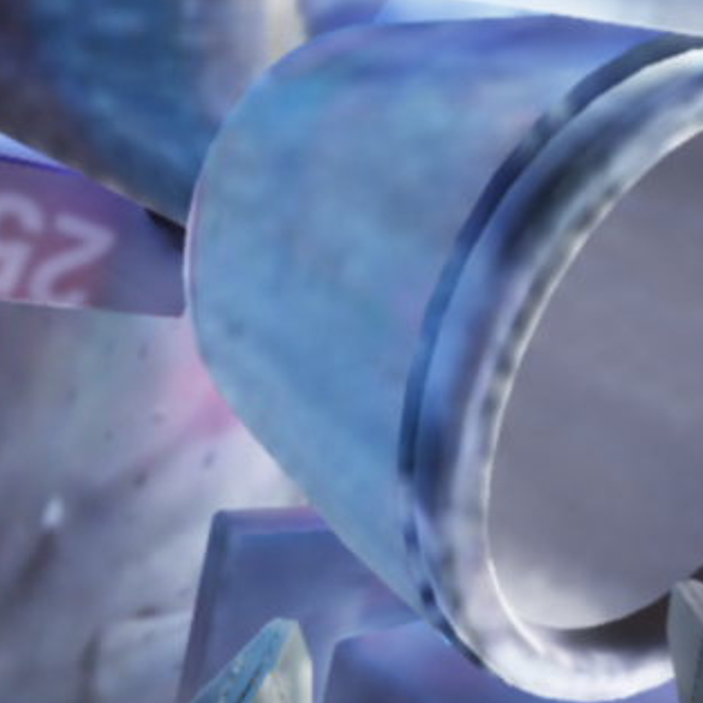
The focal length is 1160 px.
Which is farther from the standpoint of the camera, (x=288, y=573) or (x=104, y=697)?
(x=104, y=697)

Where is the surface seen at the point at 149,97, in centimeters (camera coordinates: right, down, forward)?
(-5.5, -6.9, 33.1)

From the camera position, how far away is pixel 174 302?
0.599 m

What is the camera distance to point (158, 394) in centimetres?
64.5

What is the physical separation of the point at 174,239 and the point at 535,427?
34.4 cm

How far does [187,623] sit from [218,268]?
17.33 inches

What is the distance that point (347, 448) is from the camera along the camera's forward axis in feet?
0.593

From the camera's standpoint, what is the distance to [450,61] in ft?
0.621

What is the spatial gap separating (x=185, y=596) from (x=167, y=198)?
321mm

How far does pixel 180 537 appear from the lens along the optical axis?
62.3 centimetres

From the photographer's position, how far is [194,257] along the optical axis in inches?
9.32

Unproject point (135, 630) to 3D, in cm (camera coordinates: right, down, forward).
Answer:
(-11.1, 14.5, 61.0)

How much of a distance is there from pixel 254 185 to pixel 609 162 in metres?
0.080

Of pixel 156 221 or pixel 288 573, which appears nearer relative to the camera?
pixel 288 573

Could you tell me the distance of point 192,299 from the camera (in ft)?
0.791

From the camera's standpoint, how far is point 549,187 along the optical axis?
0.156 metres

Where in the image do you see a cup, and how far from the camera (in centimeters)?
(605, 297), 26.8 centimeters
